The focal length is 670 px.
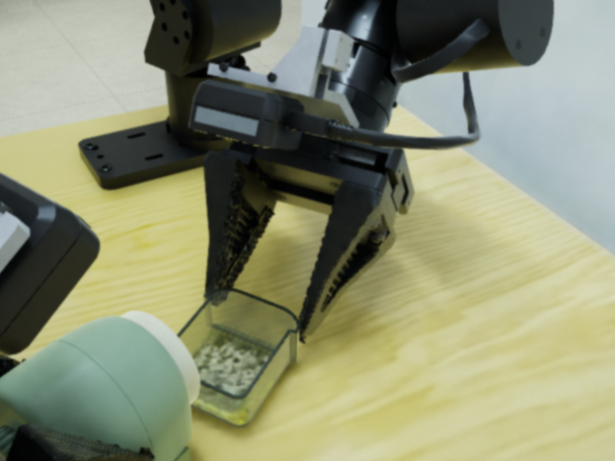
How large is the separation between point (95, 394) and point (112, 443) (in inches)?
0.72

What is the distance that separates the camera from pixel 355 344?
1.191ft

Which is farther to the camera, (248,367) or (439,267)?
(439,267)

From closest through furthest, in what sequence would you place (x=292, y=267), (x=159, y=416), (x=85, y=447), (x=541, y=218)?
(x=85, y=447) → (x=159, y=416) → (x=292, y=267) → (x=541, y=218)

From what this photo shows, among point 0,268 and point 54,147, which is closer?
point 0,268

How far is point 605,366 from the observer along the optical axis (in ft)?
1.158

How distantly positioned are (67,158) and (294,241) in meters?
0.208

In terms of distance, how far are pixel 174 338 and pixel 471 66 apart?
200mm

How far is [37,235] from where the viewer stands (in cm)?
17.3

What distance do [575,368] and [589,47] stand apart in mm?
219

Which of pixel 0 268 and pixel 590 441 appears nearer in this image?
pixel 0 268

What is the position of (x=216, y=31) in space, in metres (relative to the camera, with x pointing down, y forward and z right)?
(-0.131, 0.436, -0.060)

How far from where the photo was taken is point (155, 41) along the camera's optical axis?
0.470 meters

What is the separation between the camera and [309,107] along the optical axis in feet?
1.086

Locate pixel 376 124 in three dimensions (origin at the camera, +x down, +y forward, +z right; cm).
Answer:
(-5.7, 36.0, 3.7)

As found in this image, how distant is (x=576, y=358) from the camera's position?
0.357 m

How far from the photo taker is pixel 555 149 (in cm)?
47.9

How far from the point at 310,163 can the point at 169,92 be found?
214 mm

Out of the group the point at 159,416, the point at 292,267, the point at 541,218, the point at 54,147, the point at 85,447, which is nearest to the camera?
the point at 85,447

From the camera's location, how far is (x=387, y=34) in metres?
0.364

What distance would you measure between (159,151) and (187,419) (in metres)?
0.286

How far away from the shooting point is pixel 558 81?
0.464 metres

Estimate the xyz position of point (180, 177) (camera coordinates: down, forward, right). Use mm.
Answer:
(-40, 501, -96)
